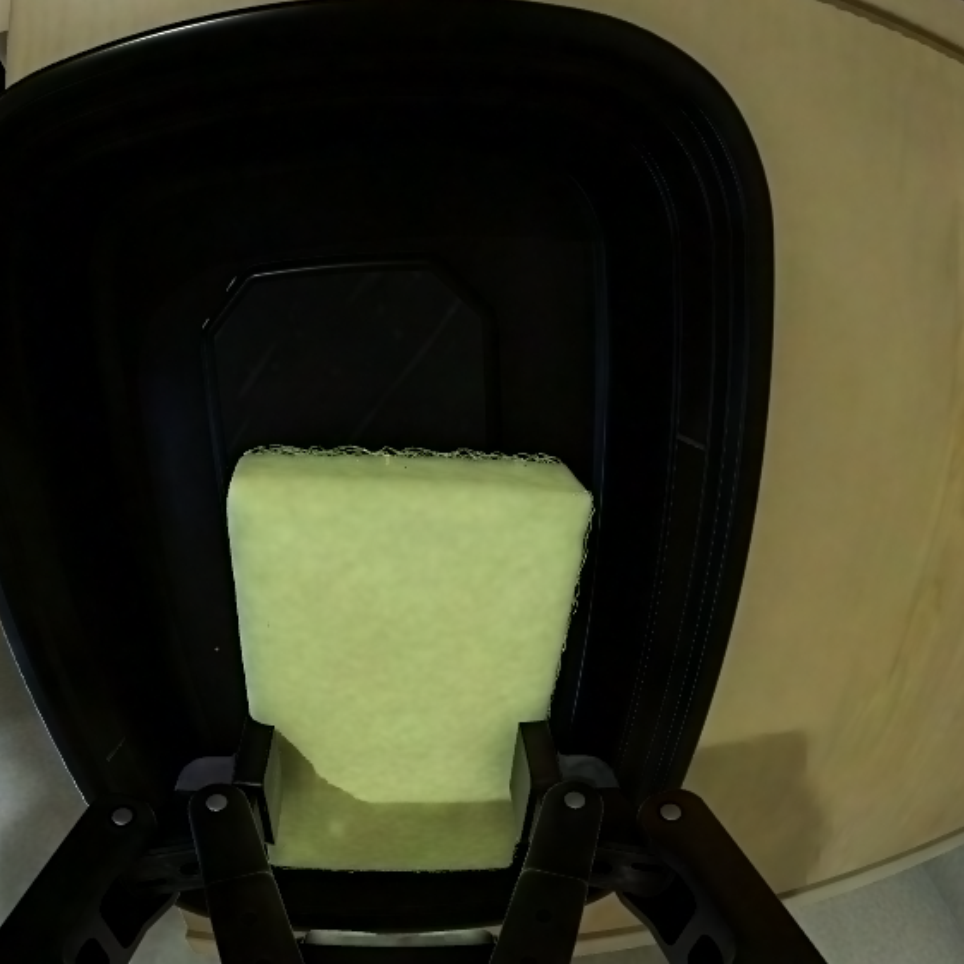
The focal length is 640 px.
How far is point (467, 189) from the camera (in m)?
0.124
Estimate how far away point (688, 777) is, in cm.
19.2
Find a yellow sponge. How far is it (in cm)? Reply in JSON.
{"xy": [419, 709], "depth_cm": 12.9}
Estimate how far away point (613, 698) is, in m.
0.150
